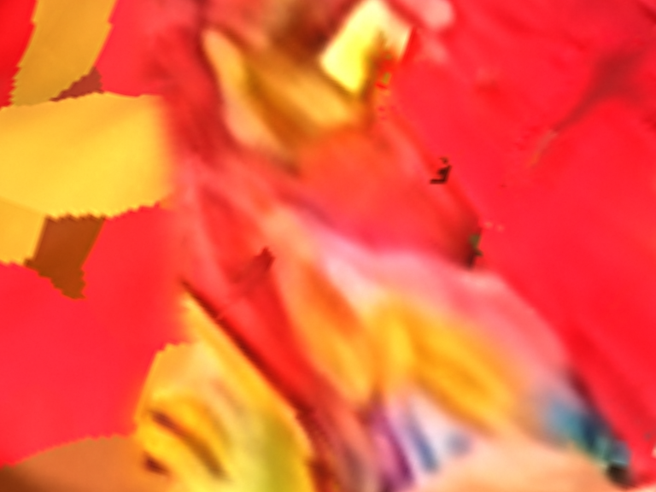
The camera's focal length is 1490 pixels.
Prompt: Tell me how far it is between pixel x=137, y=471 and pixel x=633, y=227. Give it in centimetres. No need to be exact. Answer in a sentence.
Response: The distance separating pixel x=137, y=471 and pixel x=633, y=227 is roughly 11cm.

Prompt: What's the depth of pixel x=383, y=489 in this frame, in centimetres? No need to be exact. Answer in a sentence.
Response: In this image, the depth of pixel x=383, y=489 is roughly 30cm.

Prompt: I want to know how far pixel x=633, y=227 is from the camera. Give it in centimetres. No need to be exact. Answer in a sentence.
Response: From the viewpoint of this photo, pixel x=633, y=227 is 31cm away.

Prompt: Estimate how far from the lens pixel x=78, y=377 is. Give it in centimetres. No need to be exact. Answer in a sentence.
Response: Looking through the camera, pixel x=78, y=377 is about 31cm away.

